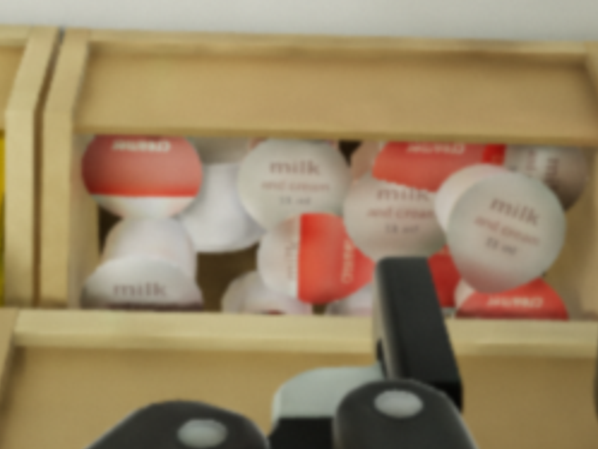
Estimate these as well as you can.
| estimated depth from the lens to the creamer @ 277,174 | 37 cm |
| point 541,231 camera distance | 36 cm |
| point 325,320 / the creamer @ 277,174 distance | 10 cm |
